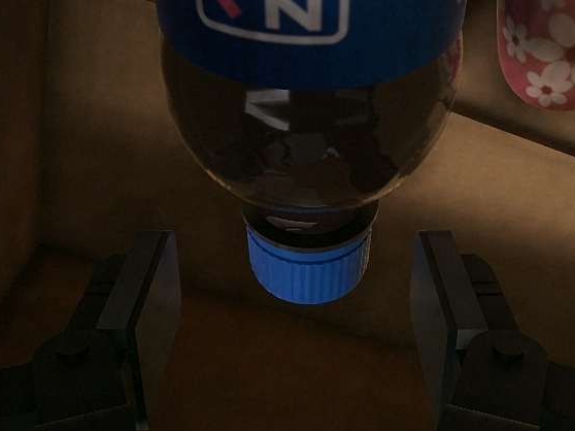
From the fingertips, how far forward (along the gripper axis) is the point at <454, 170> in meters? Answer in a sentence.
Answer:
The approach-axis offset between the TCP and the point at <454, 170> is 0.045 m.
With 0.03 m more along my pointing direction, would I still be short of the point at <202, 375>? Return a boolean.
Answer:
true
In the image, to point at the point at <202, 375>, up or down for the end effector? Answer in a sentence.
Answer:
To line up on the point at <202, 375>, the camera view shows the gripper should go down.
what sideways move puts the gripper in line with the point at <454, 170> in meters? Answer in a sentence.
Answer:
Measured sideways from the fingers, the position of the point at <454, 170> is 0.041 m right.
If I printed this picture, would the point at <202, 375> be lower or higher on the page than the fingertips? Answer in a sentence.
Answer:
In the picture, the point at <202, 375> appears lower than the fingertips.
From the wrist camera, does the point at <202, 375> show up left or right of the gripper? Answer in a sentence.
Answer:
Aligning the TCP with the point at <202, 375> requires a shift to the left.
